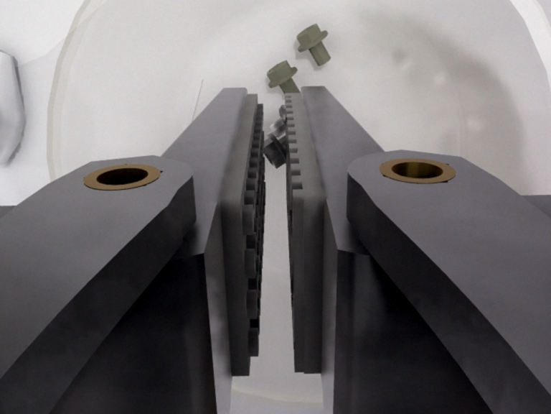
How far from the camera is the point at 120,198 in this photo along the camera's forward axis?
1.52 inches

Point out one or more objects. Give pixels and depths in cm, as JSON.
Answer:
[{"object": "olive-grey screw", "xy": [307, 39], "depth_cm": 11.7}]

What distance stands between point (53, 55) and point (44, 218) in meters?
0.11

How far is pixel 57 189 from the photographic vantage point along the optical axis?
0.04 meters

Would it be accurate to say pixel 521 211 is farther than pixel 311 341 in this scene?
No

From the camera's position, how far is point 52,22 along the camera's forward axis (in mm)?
131

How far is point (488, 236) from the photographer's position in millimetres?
32

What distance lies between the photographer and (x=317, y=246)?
5.4 centimetres

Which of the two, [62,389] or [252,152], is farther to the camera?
[252,152]

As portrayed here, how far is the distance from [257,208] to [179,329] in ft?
0.09

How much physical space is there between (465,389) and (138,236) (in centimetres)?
3.0

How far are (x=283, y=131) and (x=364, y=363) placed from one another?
0.09m

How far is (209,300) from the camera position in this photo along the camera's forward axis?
0.04 m

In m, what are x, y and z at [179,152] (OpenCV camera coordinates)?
(-0.011, -0.007, 0.064)

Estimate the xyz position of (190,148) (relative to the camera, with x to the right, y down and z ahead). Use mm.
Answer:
(-10, -7, 65)

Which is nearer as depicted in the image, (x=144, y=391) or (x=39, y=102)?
(x=144, y=391)

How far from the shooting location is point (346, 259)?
0.04 metres

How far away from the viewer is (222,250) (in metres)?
0.05
